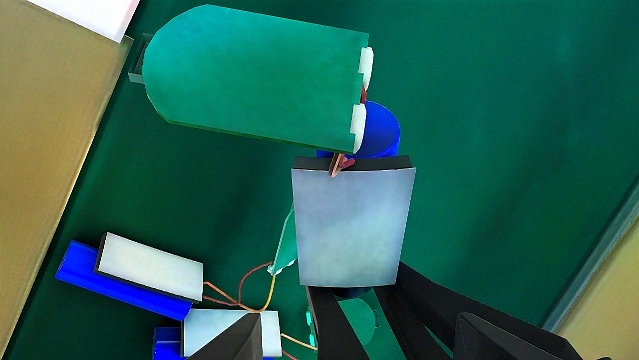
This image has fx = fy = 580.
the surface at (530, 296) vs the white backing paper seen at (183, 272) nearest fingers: the white backing paper seen at (183, 272)
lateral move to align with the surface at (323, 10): left: 6 mm
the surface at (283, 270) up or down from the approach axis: down
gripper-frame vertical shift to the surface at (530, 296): down: 139 mm
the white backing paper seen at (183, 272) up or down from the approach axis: down
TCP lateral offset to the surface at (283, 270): left: 29 mm
